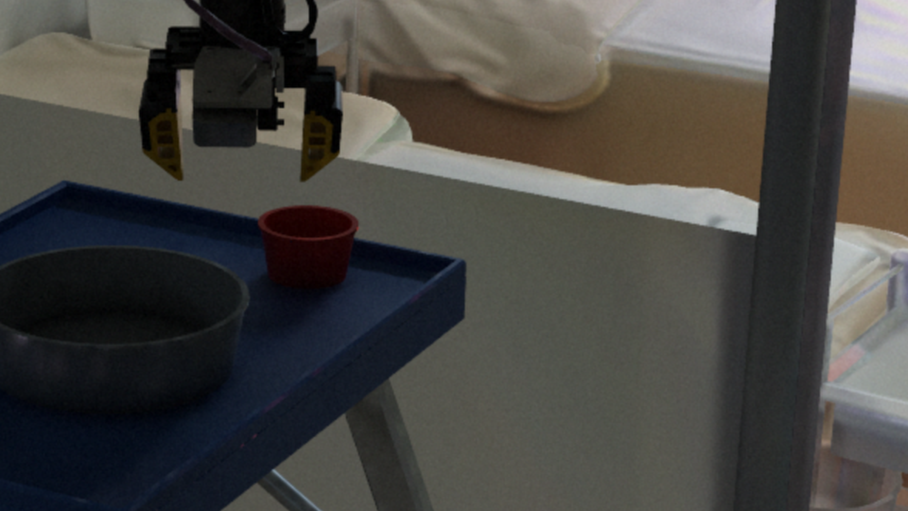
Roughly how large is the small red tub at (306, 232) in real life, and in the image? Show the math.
Physical size ≈ 6.2 cm
Opposite edges: (264, 247), (352, 247)
Apparent size = 352 − 264 = 88 px
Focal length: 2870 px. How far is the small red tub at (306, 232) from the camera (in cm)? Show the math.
Distance = focal length × physical size / apparent size = 2870 × 6.2 / 88 = 202.2 cm
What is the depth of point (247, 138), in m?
1.864
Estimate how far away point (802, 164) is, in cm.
217.7
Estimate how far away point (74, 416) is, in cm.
181.2
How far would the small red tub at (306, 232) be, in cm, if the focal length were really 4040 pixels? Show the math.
Distance = focal length × physical size / apparent size = 4040 × 6.2 / 88 = 284.6 cm
